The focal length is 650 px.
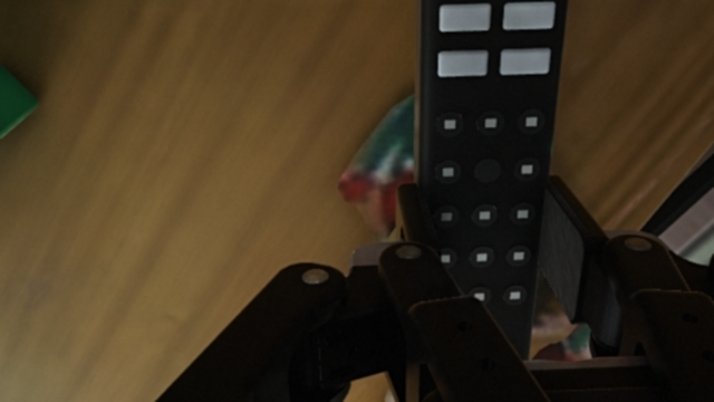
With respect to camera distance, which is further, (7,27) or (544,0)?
(7,27)

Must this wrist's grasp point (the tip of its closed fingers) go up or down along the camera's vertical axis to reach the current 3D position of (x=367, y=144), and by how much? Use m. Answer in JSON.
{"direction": "up", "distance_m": 0.020}

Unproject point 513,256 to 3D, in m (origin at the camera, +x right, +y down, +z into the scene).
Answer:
(0.040, 0.014, 0.167)

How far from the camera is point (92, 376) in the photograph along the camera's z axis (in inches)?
9.25

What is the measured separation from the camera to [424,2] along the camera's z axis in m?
0.141

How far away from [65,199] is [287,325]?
0.426 ft

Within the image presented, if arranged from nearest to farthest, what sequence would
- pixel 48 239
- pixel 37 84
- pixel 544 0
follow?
pixel 544 0
pixel 37 84
pixel 48 239

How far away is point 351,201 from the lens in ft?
0.687

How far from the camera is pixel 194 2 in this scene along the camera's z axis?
0.607 feet

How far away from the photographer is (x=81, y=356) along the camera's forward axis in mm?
231

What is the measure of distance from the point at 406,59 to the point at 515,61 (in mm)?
55

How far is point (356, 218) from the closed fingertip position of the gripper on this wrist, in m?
0.052

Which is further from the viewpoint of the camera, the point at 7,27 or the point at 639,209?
the point at 639,209

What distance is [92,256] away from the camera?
0.216 m

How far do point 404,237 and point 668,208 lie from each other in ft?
4.142

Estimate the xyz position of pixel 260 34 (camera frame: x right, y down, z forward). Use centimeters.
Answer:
(-2.8, -4.9, 18.9)

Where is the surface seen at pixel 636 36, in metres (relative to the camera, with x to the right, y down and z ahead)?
(0.084, -0.049, 0.195)

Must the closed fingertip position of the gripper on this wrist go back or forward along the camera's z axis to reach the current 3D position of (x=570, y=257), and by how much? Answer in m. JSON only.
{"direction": "back", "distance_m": 0.029}

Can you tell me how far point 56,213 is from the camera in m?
0.209

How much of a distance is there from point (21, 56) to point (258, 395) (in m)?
0.141

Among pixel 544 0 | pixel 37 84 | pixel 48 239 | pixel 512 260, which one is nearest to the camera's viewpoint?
pixel 544 0

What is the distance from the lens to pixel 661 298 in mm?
104

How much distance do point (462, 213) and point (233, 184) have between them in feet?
0.264

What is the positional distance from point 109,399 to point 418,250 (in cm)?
16.6

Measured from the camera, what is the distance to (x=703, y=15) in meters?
0.194

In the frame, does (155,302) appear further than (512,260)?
Yes

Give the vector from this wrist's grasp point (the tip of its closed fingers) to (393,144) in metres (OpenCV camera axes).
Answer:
(-0.020, -0.020, 0.029)
